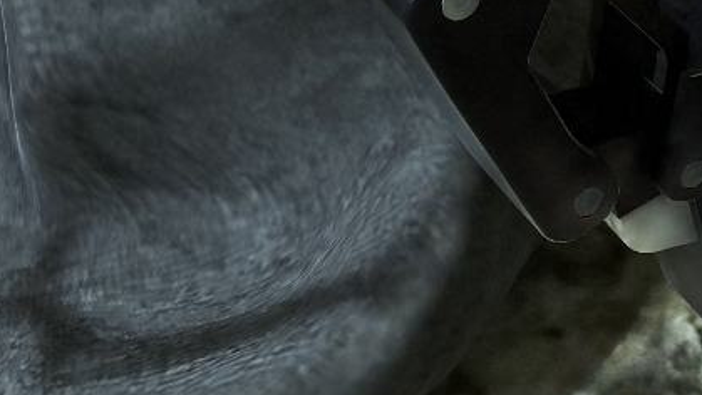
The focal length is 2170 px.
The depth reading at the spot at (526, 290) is 0.46 m.
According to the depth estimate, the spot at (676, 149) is 0.33 m from the camera.
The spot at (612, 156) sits 0.33 m from the camera.
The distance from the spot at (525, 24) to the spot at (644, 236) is 0.06 m.
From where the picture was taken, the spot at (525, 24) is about 0.30 m away.
